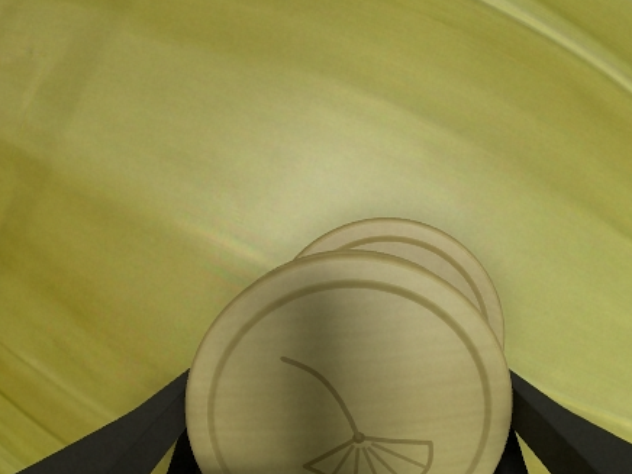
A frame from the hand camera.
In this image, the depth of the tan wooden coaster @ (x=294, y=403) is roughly 86 millimeters.
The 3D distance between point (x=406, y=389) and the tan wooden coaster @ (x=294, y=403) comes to 25 millimeters.
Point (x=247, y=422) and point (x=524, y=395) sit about 63 millimeters from each other.
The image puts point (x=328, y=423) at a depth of 85 millimeters.
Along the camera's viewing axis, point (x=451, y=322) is 85 millimeters out.
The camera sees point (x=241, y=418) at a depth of 86 millimeters.
